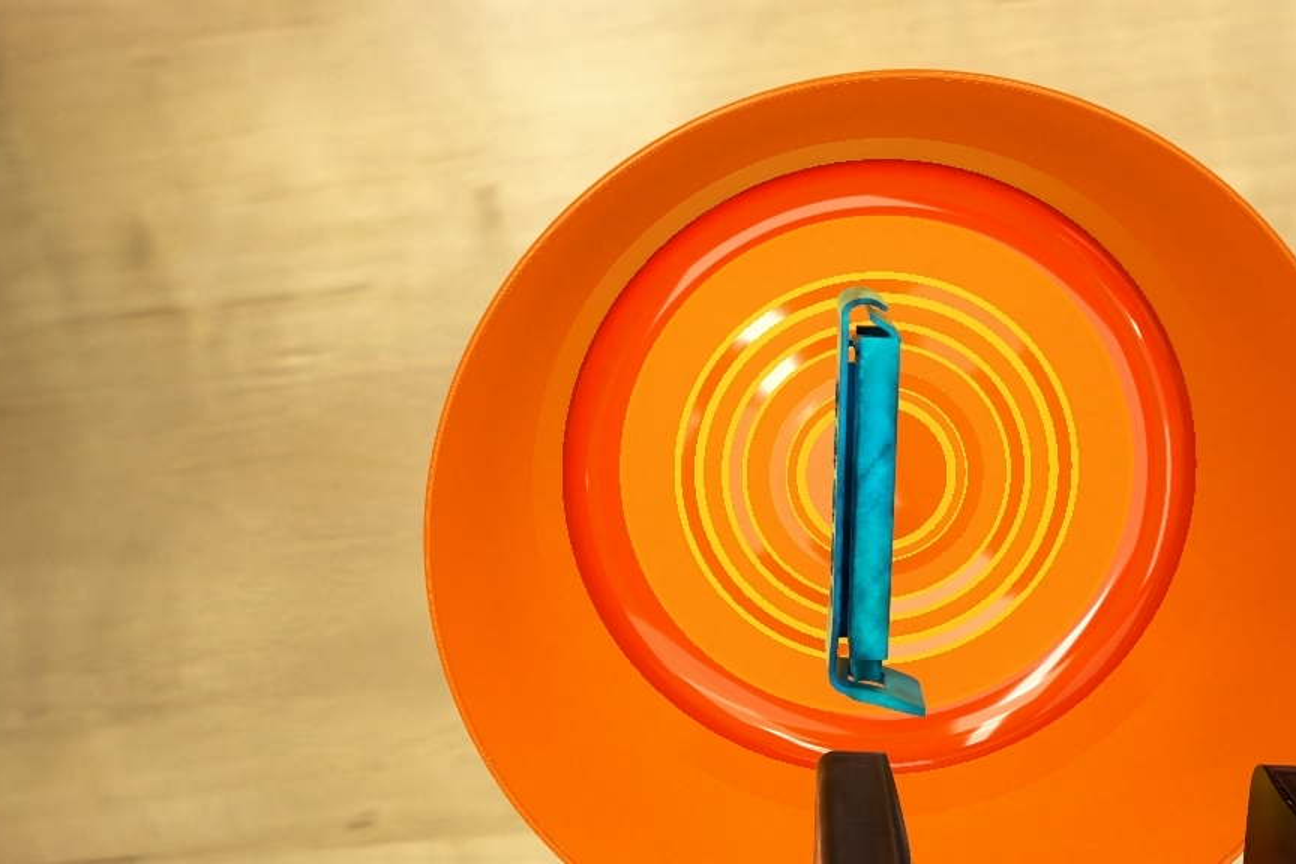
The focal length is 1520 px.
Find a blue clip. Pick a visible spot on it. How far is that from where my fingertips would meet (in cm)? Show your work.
Where the fingertips would meet: at (1057, 832), depth ≈ 16.1 cm
Blue clip: at (860, 398), depth ≈ 21.7 cm
Ahead = object depth - fingertip depth = 21.7 - 16.1 = 5.6 cm
Right of the fingertips ≈ -1.7 cm
Down from the fingertips ≈ -4.7 cm
Total distance = √(ahead² + right² + down²) = √(5.6² + (-1.7)² + (-4.7)²) = 7.5 cm
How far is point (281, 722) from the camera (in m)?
0.247
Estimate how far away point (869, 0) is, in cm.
22.2
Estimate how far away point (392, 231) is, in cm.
23.0
